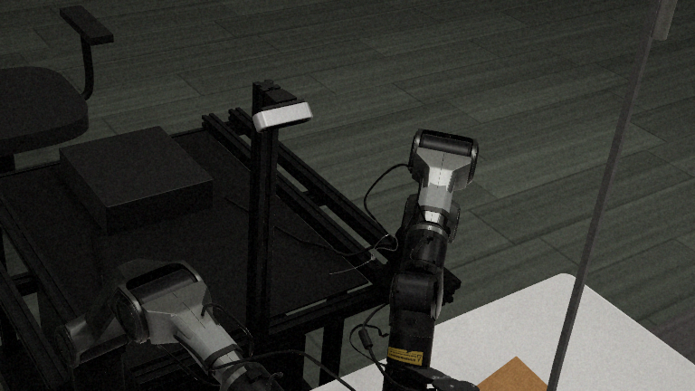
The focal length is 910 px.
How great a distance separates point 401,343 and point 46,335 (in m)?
1.21

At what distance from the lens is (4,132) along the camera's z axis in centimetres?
260.6

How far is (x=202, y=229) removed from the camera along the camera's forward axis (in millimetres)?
1832

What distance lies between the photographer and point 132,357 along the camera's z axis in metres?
1.50

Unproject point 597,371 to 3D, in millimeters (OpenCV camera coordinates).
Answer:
(425, 299, 1552)

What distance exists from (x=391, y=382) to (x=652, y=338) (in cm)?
70.4

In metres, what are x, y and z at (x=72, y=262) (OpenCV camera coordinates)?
(-0.513, 0.126, 1.705)

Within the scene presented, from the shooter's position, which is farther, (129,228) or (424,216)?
(129,228)

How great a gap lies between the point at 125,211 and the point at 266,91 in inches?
23.17

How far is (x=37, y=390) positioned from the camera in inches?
82.15

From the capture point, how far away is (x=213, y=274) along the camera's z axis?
5.610 ft

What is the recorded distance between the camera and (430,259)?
1188 mm

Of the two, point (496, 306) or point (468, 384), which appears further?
point (496, 306)

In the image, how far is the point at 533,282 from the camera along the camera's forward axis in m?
3.01

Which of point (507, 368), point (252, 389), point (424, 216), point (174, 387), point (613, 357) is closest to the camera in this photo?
point (252, 389)

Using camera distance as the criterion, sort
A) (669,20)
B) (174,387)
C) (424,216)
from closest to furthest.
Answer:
(669,20), (424,216), (174,387)

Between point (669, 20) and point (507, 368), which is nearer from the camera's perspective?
point (669, 20)

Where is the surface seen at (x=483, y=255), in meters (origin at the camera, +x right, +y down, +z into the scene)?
(0.465, 0.206, 3.121)

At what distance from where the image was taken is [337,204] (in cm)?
190.9

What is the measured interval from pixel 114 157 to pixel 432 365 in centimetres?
81.5

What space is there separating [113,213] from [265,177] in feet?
1.61

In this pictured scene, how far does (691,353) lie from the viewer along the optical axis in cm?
277.2

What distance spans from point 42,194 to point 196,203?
32.4 centimetres
